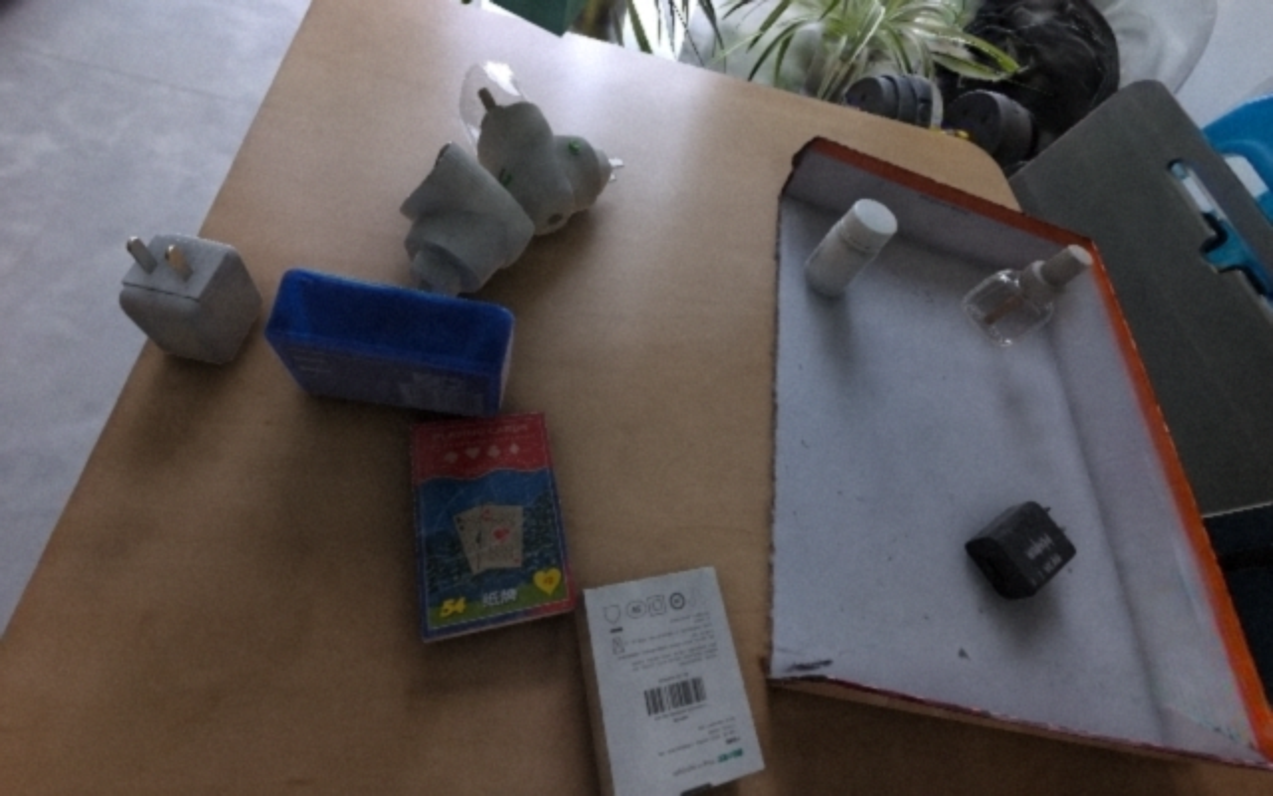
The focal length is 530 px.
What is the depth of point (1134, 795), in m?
0.26
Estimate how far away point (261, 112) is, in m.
0.32
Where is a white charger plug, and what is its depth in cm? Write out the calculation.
Location: (187, 313)
Opposite edges: (178, 355), (201, 239)
Size in the image = √((201 − 178)² + (355 − 239)²) = 118 px
Real size ≈ 5.1 cm
Depth = focal length × real size ÷ size in the image = 530 × 5.1 ÷ 118 = 22.9 cm
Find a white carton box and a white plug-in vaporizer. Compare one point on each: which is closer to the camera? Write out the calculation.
White carton box: pixel (671, 681), depth ≈ 20.7 cm
White plug-in vaporizer: pixel (466, 225), depth ≈ 26.1 cm
Comparison: 20.7 < 26.1
Answer: white carton box
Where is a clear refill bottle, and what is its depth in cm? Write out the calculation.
Location: (1007, 301)
Opposite edges: (980, 282), (1032, 334)
Size in the image = √((1032 − 980)² + (334 − 282)²) = 74 px
Real size ≈ 4.8 cm
Depth = focal length × real size ÷ size in the image = 530 × 4.8 ÷ 74 = 34.4 cm
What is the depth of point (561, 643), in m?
0.23
